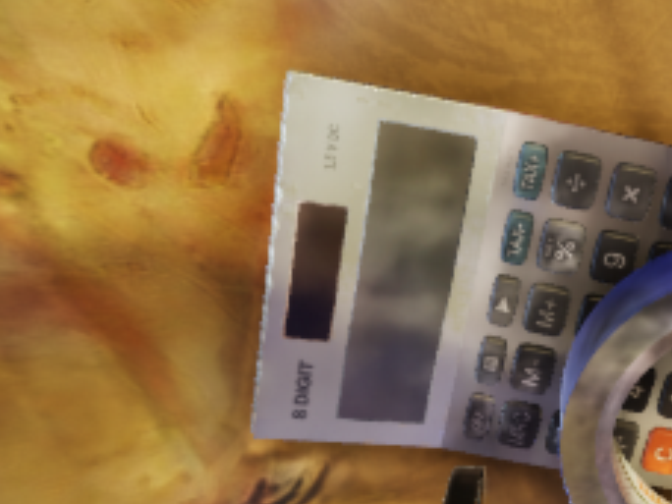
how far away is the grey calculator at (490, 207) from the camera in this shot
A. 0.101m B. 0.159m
B

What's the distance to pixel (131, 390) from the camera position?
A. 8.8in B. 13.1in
A

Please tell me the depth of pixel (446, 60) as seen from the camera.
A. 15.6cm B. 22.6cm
A

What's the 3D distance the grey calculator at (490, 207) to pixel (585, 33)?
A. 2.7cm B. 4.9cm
B

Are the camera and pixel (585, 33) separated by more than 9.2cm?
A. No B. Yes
B

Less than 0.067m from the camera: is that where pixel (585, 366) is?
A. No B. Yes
A

